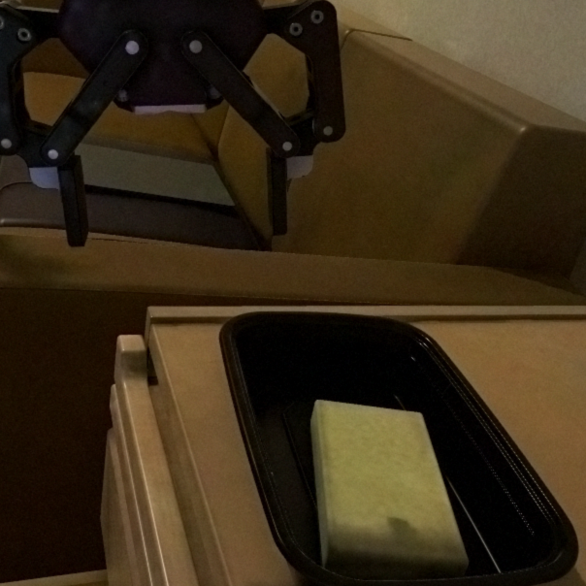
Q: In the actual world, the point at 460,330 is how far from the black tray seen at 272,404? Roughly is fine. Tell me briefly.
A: Around 0.21 metres, point to point.
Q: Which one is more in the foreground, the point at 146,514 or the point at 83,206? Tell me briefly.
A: The point at 83,206.
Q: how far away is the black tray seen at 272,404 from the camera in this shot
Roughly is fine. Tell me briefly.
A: 0.45 metres.
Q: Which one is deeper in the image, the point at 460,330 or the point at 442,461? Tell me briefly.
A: Farther: the point at 460,330
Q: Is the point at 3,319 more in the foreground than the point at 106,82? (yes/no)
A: No.
